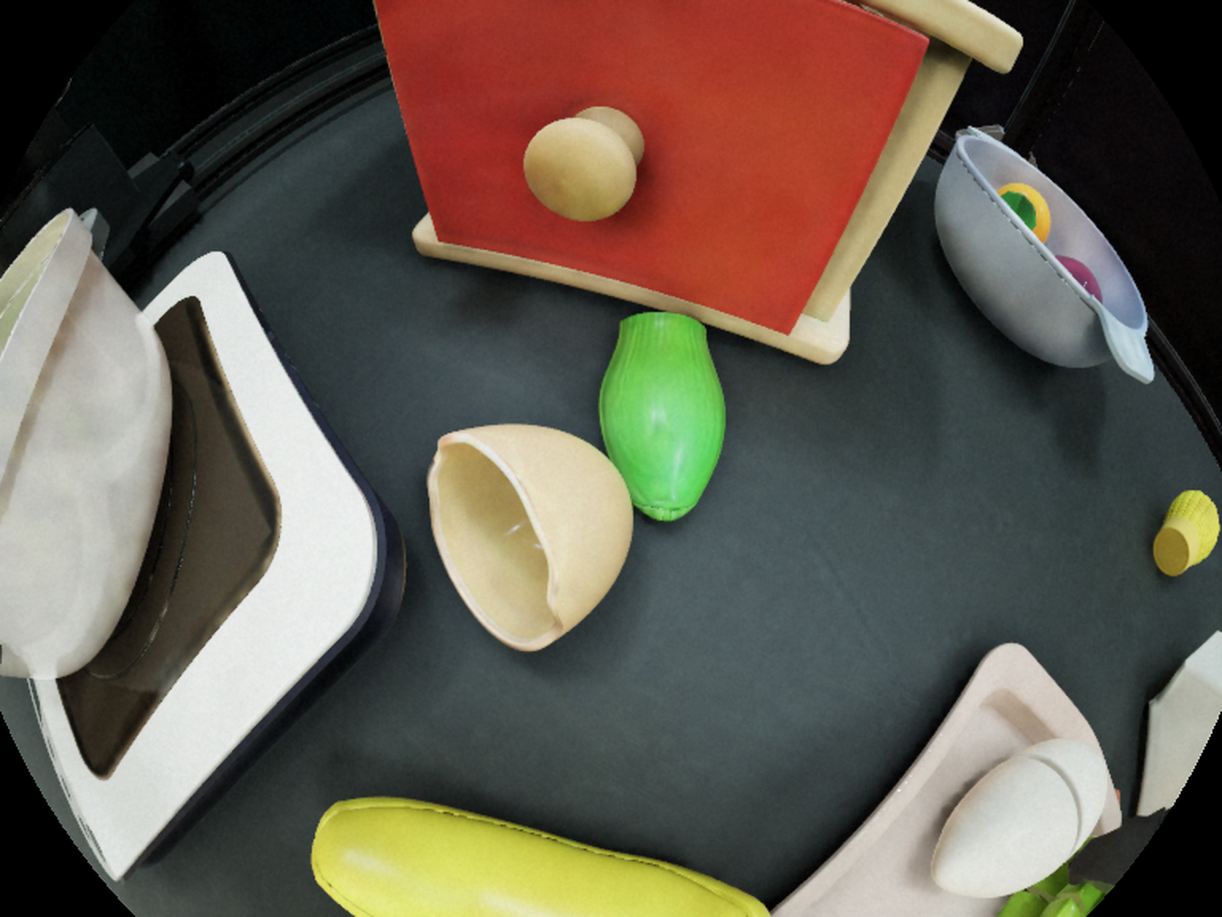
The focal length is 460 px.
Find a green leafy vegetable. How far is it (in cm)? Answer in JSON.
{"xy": [673, 392], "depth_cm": 11.1}
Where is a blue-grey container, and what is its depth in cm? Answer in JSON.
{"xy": [1084, 338], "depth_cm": 9.8}
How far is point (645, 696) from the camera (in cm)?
9.4
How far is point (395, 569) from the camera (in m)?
0.085
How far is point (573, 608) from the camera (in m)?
0.071
